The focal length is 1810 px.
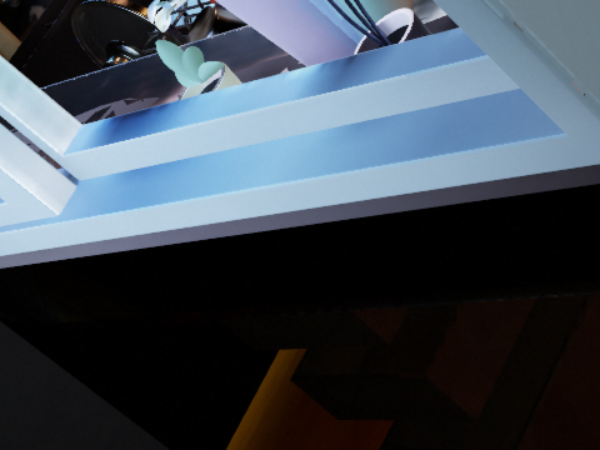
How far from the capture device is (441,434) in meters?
2.408

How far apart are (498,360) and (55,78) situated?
61.0cm

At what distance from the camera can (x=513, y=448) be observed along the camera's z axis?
2481 millimetres

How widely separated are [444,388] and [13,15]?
99.6 centimetres

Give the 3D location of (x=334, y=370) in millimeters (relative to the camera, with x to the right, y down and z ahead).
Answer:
(44, 186, 2315)

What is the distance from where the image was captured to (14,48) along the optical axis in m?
2.211

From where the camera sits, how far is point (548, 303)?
2.542 metres

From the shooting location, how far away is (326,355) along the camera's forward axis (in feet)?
7.578

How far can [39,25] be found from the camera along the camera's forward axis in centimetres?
207.2

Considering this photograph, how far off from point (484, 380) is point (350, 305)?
66.5 centimetres

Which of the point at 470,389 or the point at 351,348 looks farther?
the point at 351,348

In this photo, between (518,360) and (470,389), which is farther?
(518,360)

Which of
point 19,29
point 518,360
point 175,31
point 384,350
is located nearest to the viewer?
point 175,31

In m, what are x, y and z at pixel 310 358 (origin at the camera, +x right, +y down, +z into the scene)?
(0.013, 0.168, 2.294)

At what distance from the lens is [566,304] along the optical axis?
256.3cm

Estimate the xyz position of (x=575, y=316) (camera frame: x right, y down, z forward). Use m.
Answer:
(0.392, 0.131, 2.571)

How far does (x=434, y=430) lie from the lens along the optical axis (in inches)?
94.53

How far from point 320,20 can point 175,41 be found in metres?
0.802

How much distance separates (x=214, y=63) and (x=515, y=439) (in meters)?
1.466

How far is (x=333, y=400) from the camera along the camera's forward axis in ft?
7.442

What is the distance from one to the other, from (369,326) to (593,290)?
777 mm

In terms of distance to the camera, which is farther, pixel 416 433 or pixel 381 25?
pixel 416 433

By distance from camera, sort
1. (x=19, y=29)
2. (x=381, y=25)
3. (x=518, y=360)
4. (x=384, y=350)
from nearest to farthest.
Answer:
(x=381, y=25)
(x=384, y=350)
(x=518, y=360)
(x=19, y=29)
